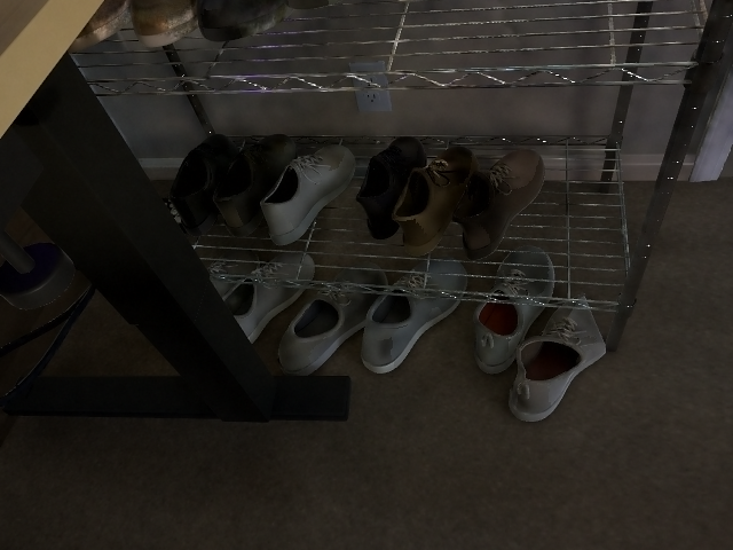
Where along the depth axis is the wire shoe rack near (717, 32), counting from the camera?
about 53.6cm

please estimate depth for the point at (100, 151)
about 56.2cm

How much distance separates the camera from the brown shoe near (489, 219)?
about 96.3cm

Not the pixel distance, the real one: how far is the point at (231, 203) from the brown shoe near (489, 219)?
about 47.8cm

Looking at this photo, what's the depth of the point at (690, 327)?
about 102.0cm

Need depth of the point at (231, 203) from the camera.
about 107.2cm

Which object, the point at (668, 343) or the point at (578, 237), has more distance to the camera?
the point at (578, 237)

